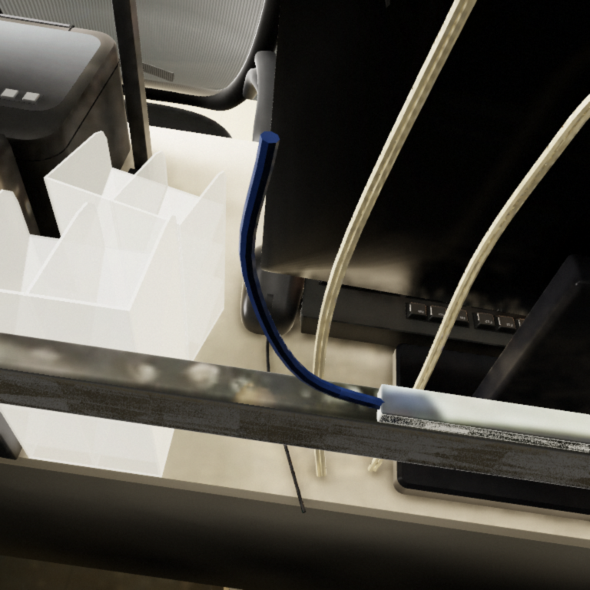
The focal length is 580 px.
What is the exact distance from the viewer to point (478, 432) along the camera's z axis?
10.43 inches

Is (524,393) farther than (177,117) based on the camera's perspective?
No

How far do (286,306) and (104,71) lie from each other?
28.5cm

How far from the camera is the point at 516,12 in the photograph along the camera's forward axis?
0.242 meters

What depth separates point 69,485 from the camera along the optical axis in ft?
1.565

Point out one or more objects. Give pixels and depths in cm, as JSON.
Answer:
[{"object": "dark blue cable", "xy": [276, 339], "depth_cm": 23.2}, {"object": "cream cable", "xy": [494, 231], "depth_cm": 30.7}]

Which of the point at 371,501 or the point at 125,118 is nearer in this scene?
the point at 371,501

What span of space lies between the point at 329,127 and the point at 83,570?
40.69 inches

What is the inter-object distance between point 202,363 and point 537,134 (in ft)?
0.647

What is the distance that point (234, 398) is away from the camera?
10.58 inches

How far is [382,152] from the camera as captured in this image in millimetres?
251

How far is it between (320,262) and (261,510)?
21.6cm

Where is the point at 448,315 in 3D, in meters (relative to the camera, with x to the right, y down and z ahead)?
(0.096, 0.013, 0.360)

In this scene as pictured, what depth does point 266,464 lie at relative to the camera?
17.63 inches

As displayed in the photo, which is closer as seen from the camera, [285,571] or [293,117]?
[293,117]

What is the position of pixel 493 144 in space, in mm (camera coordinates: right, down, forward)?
(100, -76, 289)

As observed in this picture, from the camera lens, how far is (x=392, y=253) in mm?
374

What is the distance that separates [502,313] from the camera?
0.539 metres
